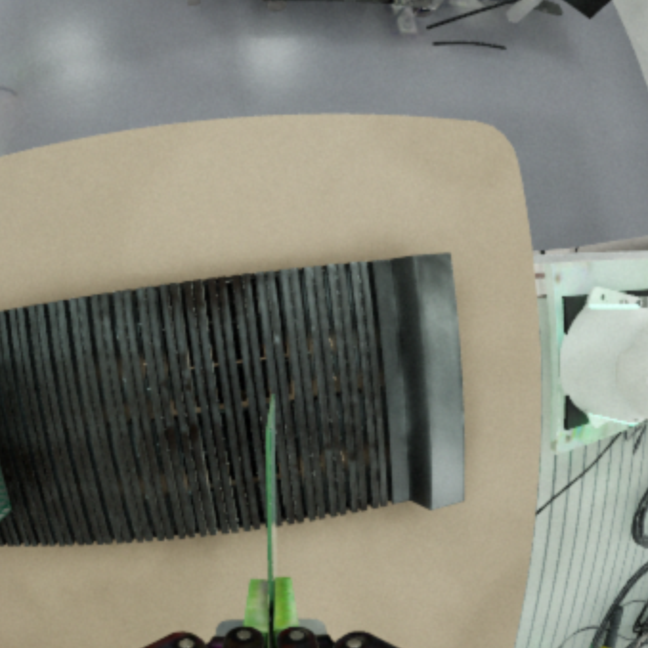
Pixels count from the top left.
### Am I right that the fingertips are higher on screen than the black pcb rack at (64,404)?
no

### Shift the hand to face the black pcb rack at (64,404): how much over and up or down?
left: 0.143 metres, up: 0.060 metres

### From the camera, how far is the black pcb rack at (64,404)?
0.274 metres

